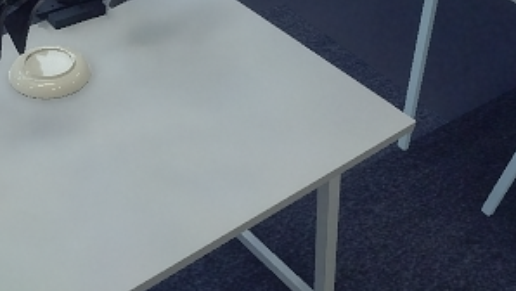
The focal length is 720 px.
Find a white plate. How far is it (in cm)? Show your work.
Location: (52, 70)
Endpoints: (9, 71), (91, 71)
Size in pixels = 91 - 9 = 82 px
True size ≈ 17.9 cm
Depth = focal length · true size / size in pixels = 720 · 17.9 / 82 = 157.2 cm
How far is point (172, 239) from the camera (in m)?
1.29
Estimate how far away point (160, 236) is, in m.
1.29
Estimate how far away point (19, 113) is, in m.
1.52
